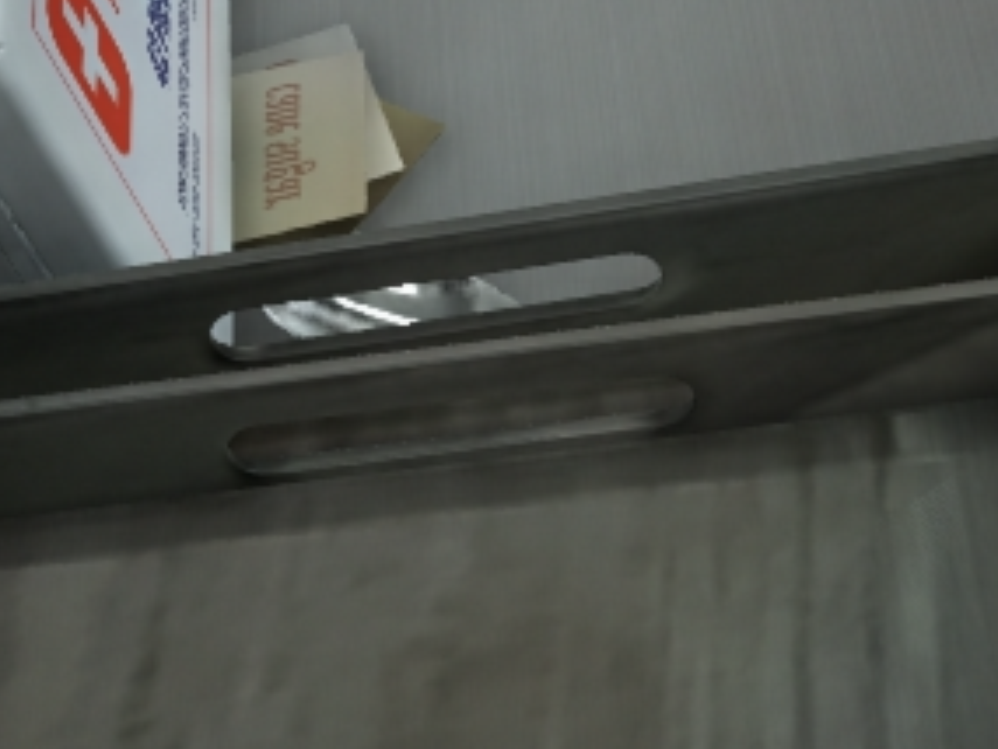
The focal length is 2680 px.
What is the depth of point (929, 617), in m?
0.51
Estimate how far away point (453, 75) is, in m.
0.70
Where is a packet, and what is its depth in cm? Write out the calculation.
Pixel: (313, 176)
Endpoints: (231, 148), (364, 145)
Span in pixels = √((364 - 231)² + (148 - 145)²) = 133 px
True span ≈ 3.5 cm
Depth = focal length × true span / span in pixels = 2680 × 3.5 / 133 = 70.5 cm
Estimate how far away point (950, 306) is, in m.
0.52
